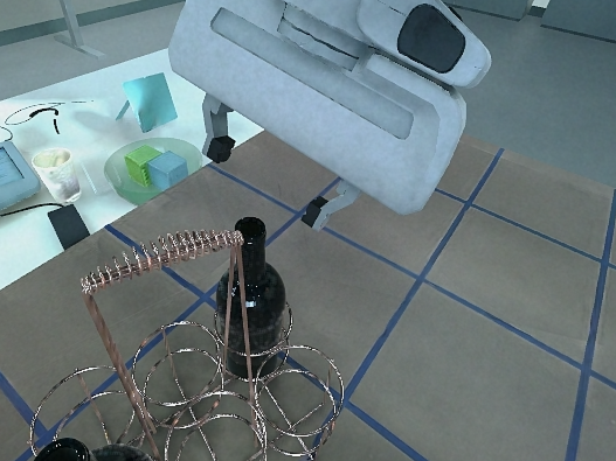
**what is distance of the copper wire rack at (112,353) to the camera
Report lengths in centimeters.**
25.3 centimetres

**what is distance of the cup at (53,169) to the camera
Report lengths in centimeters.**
74.5 centimetres

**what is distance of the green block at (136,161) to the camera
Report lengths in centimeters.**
82.6 centimetres

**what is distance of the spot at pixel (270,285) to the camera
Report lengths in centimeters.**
38.6 centimetres

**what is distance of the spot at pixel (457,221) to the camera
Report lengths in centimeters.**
75.0 centimetres

